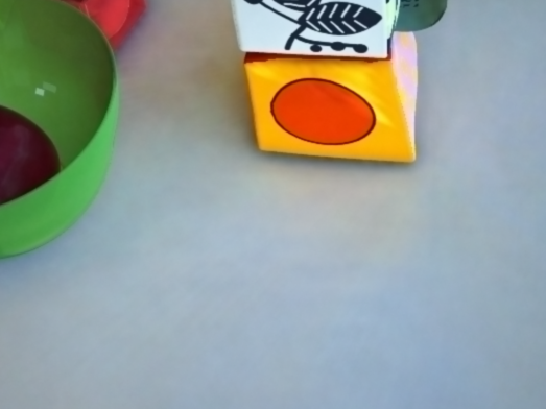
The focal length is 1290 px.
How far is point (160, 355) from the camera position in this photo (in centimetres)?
65.8

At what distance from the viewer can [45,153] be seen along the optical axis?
0.673m

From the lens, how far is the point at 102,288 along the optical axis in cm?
68.6

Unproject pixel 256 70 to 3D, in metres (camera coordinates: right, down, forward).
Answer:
(-0.009, -0.069, 0.665)

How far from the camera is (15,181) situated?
656 millimetres

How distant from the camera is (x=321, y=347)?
650mm

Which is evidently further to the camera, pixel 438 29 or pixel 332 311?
pixel 438 29

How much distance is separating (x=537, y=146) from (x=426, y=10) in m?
0.105

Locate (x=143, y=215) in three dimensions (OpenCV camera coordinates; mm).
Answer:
(-72, 6, 711)

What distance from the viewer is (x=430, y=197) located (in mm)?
696

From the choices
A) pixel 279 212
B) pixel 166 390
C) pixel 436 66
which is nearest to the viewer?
pixel 166 390

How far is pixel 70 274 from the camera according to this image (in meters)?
0.693

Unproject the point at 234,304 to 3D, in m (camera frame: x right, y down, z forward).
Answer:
(-0.020, 0.052, 0.671)

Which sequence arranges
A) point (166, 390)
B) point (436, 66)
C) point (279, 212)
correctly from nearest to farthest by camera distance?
point (166, 390)
point (279, 212)
point (436, 66)

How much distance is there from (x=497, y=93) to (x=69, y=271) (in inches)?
10.26

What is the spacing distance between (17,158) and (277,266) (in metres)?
0.146

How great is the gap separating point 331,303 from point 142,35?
0.229 meters

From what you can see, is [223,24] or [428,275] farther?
[223,24]

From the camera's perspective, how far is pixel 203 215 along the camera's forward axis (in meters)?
0.707

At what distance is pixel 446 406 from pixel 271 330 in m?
0.098

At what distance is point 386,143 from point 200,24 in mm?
161

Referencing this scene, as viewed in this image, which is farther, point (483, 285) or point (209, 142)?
point (209, 142)

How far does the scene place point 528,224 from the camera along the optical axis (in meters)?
0.679
